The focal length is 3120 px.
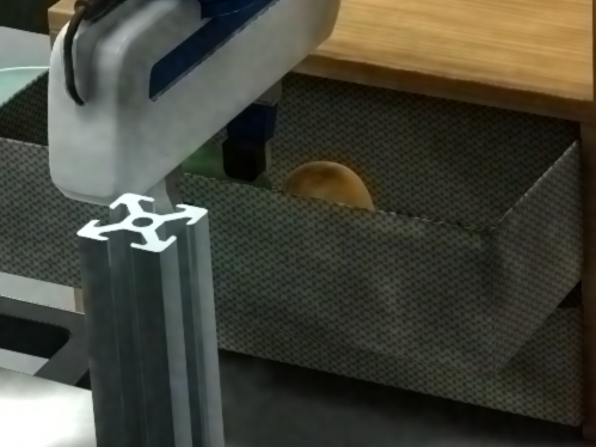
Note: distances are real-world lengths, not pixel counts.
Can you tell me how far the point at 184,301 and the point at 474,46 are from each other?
0.670 m

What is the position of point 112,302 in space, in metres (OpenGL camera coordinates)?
(-0.047, -0.020, -0.798)

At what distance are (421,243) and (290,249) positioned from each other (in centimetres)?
6.7

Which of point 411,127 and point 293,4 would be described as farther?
point 411,127

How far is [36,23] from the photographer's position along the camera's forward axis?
7.101ft

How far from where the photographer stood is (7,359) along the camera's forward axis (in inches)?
62.30

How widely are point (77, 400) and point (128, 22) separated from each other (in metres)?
0.215

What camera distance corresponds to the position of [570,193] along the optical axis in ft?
4.629

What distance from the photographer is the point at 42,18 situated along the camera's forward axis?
216.1 centimetres

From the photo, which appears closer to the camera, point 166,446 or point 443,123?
point 166,446

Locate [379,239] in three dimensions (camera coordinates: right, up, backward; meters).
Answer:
(0.036, -0.007, -1.365)

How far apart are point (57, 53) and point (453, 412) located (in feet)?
1.118

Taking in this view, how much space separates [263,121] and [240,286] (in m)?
0.076

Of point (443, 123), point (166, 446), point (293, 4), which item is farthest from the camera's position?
point (443, 123)

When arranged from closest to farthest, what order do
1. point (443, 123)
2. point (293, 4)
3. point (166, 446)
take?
point (166, 446) < point (293, 4) < point (443, 123)

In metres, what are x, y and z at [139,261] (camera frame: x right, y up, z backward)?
(-0.040, -0.009, -0.786)

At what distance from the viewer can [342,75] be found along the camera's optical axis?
1.460 metres

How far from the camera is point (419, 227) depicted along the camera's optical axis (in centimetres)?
135.1

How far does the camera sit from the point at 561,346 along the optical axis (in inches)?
57.46

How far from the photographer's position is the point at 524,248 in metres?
1.373

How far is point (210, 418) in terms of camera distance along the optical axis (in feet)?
2.699

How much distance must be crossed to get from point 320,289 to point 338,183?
0.049 meters
